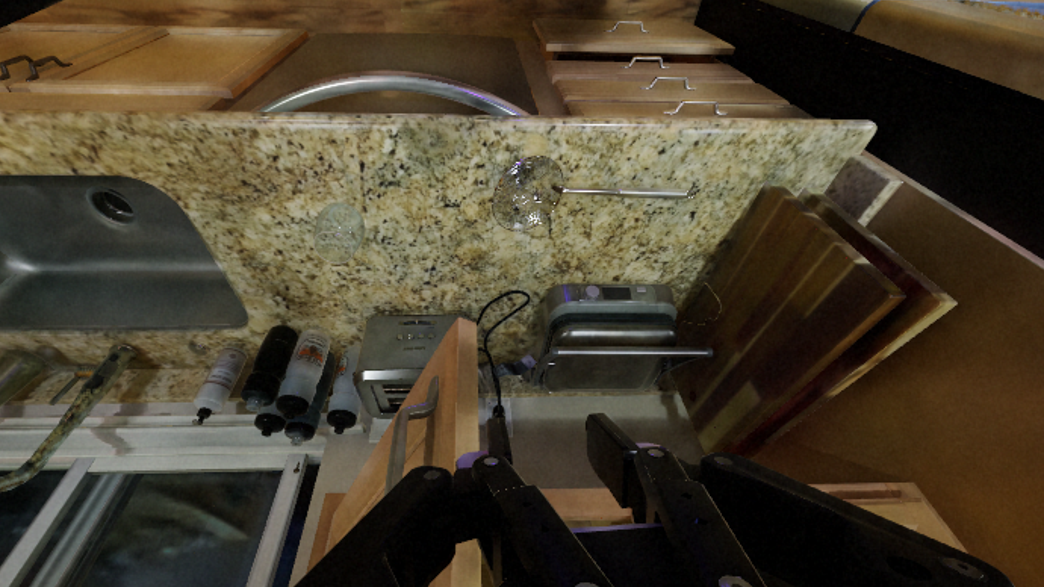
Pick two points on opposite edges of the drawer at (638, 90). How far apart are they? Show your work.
Actual span ≈ 48.0 cm
Endpoints: (555, 92), (769, 89)
Span in pixels = √((769 − 555)² + (92 − 89)²) = 214 px
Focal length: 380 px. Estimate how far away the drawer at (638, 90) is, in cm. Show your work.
Depth = focal length × actual span / span in pixels = 380 × 48.0 / 214 = 85.2 cm
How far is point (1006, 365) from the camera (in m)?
0.500
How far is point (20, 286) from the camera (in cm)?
104.1
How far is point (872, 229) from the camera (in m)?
0.667
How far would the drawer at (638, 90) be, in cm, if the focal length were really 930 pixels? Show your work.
Depth = focal length × actual span / span in pixels = 930 × 48.0 / 214 = 208.6 cm
